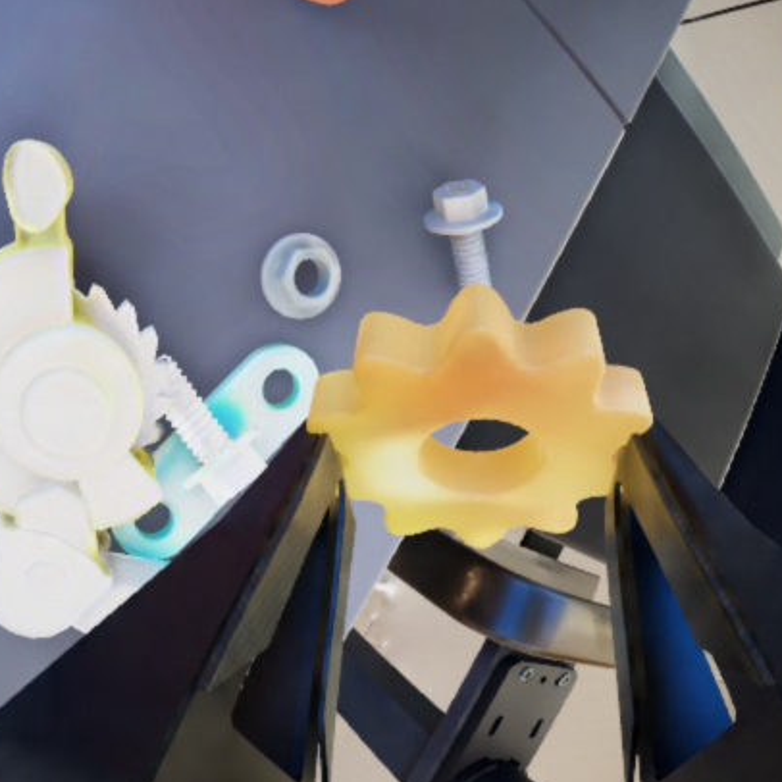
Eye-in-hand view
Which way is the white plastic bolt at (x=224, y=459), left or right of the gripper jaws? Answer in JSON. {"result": "left"}
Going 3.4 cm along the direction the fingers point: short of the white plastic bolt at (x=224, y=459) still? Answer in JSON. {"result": true}
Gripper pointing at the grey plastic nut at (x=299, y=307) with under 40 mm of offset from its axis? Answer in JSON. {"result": false}
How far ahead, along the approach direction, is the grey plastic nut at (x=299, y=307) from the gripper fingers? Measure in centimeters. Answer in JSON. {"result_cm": 12.5}
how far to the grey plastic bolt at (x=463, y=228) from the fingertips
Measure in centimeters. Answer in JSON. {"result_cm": 16.1}
